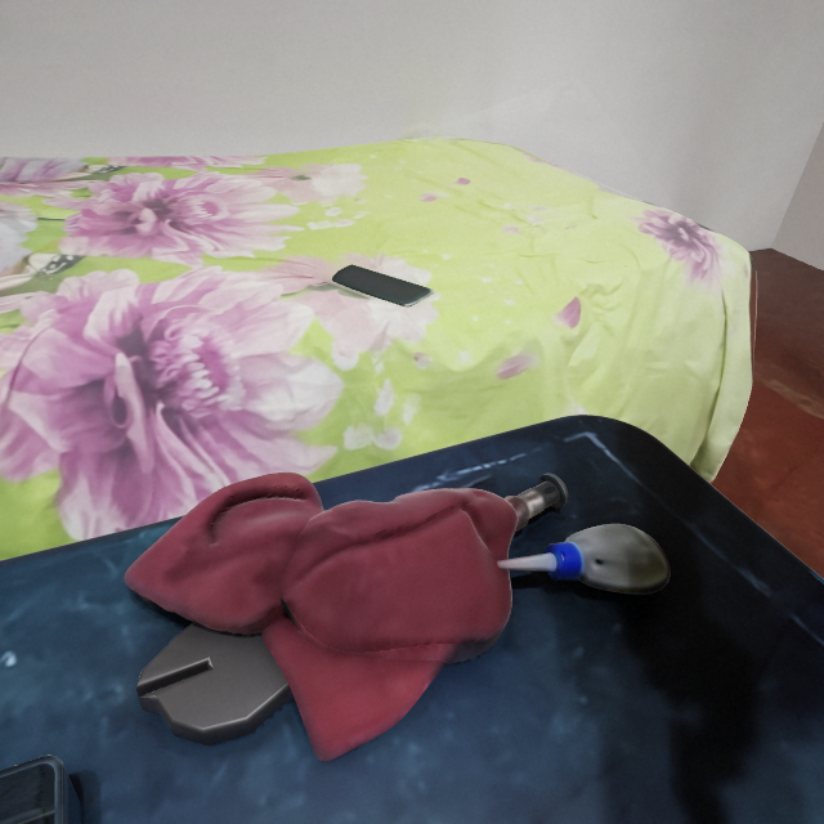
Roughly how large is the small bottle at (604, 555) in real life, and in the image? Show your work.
Actual size ≈ 5.7 cm
Edge pixels: (547, 546), (669, 566)
Size in pixels = √((669 - 547)² + (566 - 546)²) = 124 px
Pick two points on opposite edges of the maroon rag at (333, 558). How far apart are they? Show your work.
Actual size ≈ 12.4 cm
Edge pixels: (246, 479), (450, 664)
Size in pixels = √((450 - 246)² + (664 - 479)²) = 275 px
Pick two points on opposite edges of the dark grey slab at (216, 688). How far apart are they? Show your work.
Actual size ≈ 4.8 cm
Edge pixels: (174, 638), (253, 731)
Size in pixels = √((253 - 174)² + (731 - 638)²) = 122 px
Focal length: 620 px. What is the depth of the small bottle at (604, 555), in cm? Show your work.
Distance = focal length × actual size / size in pixels = 620 × 5.7 / 124 = 28.5 cm
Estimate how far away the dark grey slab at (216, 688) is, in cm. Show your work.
Distance = focal length × actual size / size in pixels = 620 × 4.8 / 122 = 24.4 cm
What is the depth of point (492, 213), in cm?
115.5
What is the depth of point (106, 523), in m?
0.75
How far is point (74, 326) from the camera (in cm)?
71.5
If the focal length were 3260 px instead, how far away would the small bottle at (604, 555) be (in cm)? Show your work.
Distance = focal length × actual size / size in pixels = 3260 × 5.7 / 124 = 149.9 cm
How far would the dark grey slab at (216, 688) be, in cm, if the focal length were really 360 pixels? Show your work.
Distance = focal length × actual size / size in pixels = 360 × 4.8 / 122 = 14.2 cm
